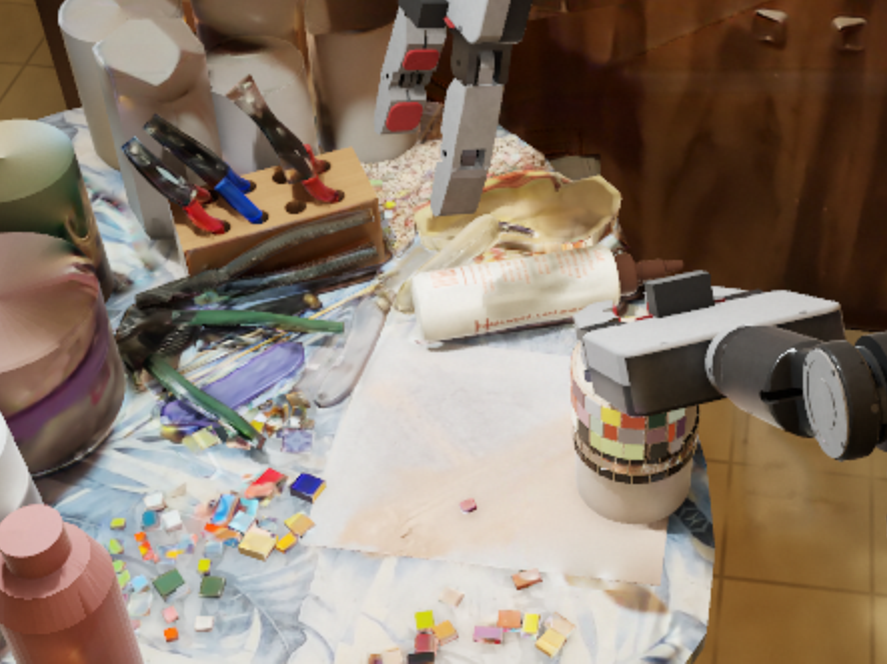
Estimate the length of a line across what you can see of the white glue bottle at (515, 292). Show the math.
True size ≈ 18.8 cm
Edge pixels: (414, 309), (618, 276)
Size in pixels = sqrt((618 - 414)^2 + (309 - 276)^2) = 207 px
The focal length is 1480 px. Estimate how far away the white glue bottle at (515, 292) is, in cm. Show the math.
Distance from the camera = focal length * true size / size in pixels = 1480 * 18.8 / 207 = 134.4 cm
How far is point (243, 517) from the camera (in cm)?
121.2
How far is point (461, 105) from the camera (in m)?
1.150
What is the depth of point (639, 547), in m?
1.199
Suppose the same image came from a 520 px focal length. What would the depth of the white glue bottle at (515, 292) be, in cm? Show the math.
Distance from the camera = focal length * true size / size in pixels = 520 * 18.8 / 207 = 47.2 cm
